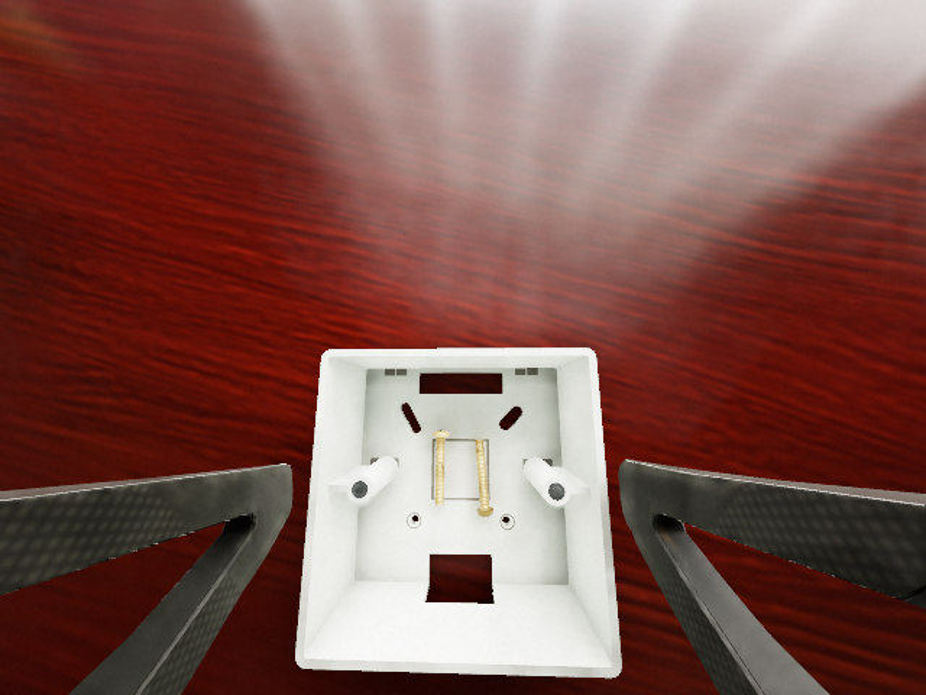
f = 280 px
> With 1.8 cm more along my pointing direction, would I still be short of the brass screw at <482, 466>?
yes
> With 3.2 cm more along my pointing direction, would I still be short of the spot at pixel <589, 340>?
yes
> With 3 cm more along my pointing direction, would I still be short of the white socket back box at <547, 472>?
no
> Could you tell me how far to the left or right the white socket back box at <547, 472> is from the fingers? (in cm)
3.0 cm to the right, more or less.
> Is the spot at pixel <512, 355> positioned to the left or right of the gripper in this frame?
Right.
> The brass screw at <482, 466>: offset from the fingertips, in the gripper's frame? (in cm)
You'd move 1.0 cm to the right, 1.0 cm down and 3.0 cm forward.
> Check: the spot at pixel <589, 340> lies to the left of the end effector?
no
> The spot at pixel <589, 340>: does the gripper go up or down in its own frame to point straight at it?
To aim directly at the spot at pixel <589, 340>, the end effector must shift, in its own frame, up.
